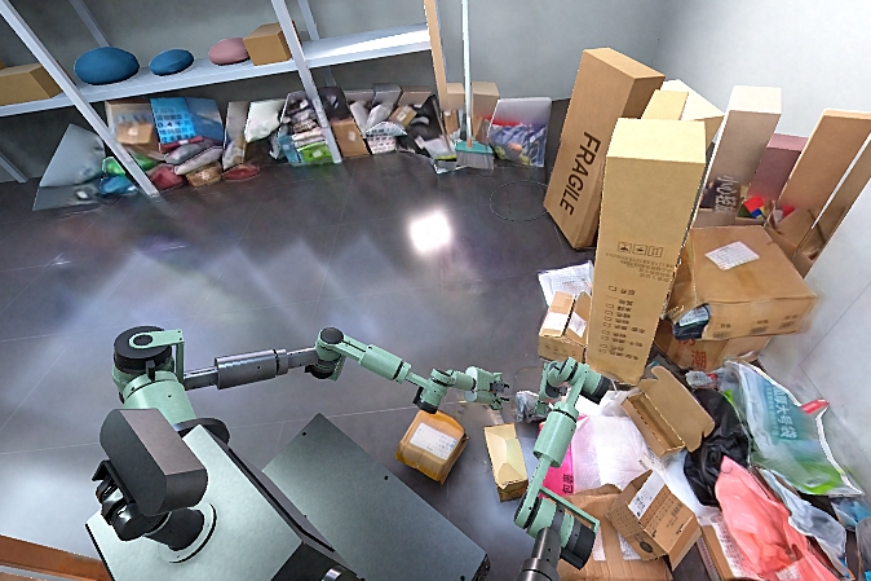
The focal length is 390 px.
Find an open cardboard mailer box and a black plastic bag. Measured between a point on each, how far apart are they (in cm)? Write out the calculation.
Open cardboard mailer box: pixel (670, 427), depth ~ 117.7 cm
Black plastic bag: pixel (732, 447), depth ~ 101.9 cm
Difference across the image ~ 7.8 cm
Depth difference = 117.7 - 101.9 = 15.8 cm
Distance = sqrt(difference across the image**2 + depth difference**2) = sqrt(7.8**2 + 15.8**2) = 17.6 cm
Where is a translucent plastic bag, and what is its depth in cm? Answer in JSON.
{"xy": [803, 447], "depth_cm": 100.5}
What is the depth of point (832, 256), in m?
1.014
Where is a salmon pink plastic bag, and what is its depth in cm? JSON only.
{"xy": [745, 522], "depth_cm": 91.5}
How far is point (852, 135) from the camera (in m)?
0.985
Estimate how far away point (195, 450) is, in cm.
58.3
